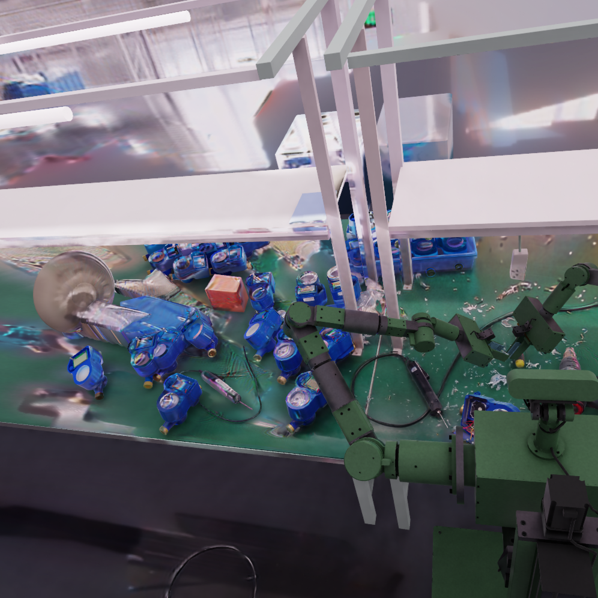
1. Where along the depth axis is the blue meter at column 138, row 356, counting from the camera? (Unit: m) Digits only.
1.86
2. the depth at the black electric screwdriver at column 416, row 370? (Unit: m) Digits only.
1.64
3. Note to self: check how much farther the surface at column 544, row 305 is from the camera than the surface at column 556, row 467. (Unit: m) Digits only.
0.40
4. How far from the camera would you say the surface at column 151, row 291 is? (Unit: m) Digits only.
2.21
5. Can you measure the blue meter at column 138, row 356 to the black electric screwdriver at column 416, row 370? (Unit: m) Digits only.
0.95
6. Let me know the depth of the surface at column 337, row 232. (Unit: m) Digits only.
1.49
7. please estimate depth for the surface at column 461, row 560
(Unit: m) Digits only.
1.67
